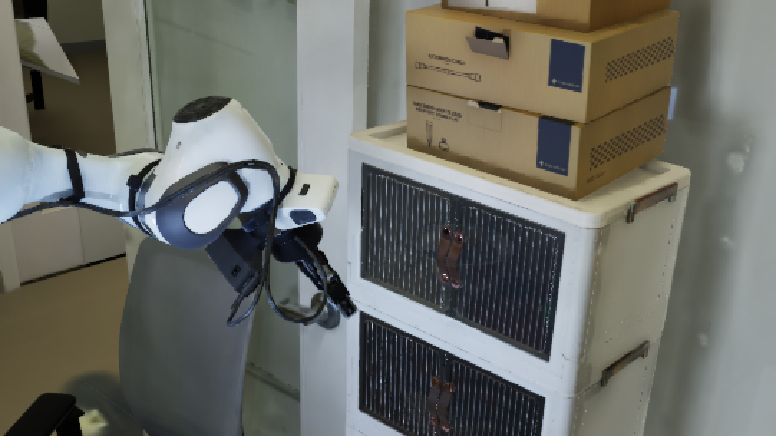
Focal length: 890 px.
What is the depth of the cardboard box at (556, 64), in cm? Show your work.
Physical size ~ 40.3 cm
Endpoints: (406, 59), (672, 68)
Apparent size = sqrt((672 - 406)**2 + (68 - 59)**2) = 266 px
Depth = focal length * physical size / apparent size = 890 * 40.3 / 266 = 134.8 cm
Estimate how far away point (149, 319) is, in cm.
227.9
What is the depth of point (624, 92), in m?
1.270
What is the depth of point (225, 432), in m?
2.147
